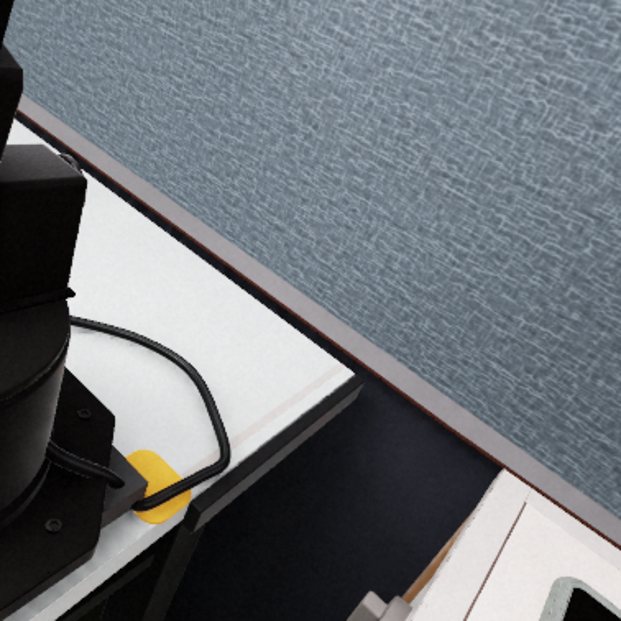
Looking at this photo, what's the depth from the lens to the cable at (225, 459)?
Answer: About 29.1 cm
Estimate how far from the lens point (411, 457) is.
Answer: About 42.4 cm
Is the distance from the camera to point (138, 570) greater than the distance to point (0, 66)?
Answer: Yes
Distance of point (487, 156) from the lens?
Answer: About 34.0 cm
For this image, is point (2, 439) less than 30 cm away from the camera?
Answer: Yes
